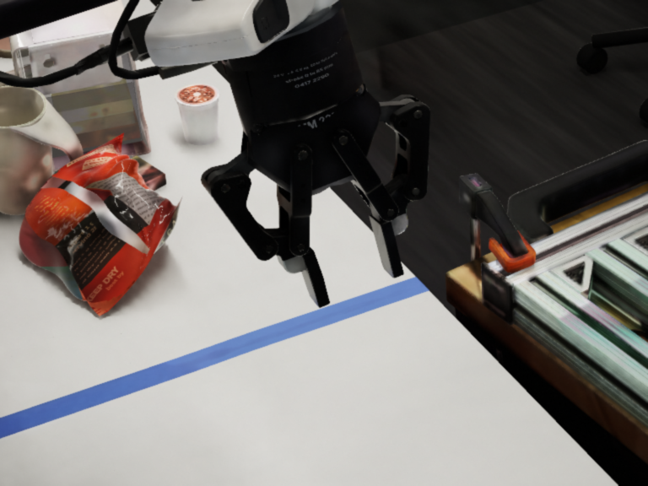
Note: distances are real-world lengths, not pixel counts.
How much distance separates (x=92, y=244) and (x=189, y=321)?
4.40 inches

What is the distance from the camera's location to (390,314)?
47.66 inches

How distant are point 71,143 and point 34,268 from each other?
11.9 centimetres

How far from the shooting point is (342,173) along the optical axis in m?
0.84

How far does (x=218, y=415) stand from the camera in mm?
1117

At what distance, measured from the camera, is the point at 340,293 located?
123.9cm

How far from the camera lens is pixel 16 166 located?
132.5cm

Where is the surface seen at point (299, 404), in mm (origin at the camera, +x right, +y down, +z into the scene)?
(-19, 125, 1123)

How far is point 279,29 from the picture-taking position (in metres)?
0.75

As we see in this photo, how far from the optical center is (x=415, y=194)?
86.1 centimetres

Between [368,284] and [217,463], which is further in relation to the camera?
[368,284]

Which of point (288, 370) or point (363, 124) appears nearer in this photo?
point (363, 124)

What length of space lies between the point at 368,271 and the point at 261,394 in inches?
7.13

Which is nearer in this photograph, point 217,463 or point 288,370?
point 217,463

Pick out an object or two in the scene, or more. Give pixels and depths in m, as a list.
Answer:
- red snack bag [109,228]: 1.244 m
- small white container [204,125]: 1.443 m

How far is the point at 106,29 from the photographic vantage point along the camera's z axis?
4.479ft

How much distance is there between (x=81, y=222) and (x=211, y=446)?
268mm

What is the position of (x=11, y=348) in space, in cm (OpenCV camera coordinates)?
(-26.0, 8.7, 120.1)
